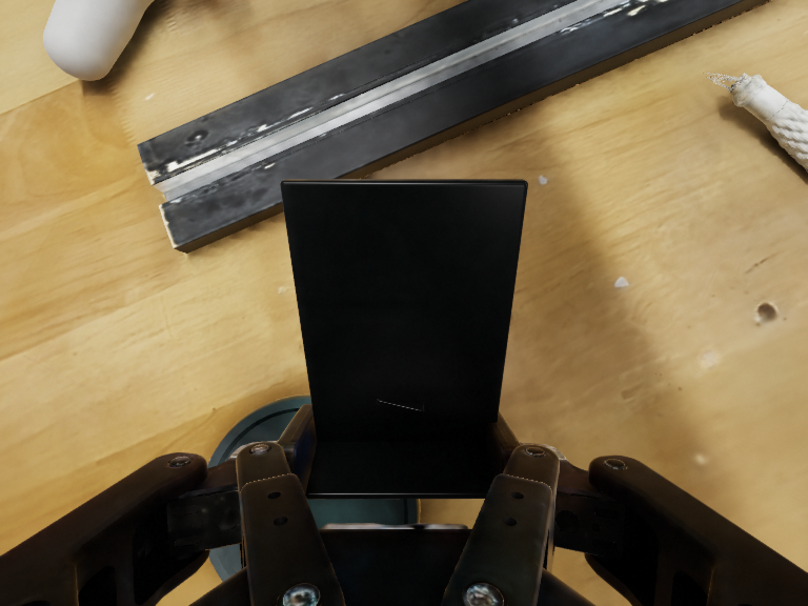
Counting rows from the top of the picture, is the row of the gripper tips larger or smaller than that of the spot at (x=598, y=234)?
larger
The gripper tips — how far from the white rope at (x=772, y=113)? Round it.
25 cm
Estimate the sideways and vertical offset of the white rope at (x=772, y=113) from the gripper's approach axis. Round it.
20 cm right, 14 cm up
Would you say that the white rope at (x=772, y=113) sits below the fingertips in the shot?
no
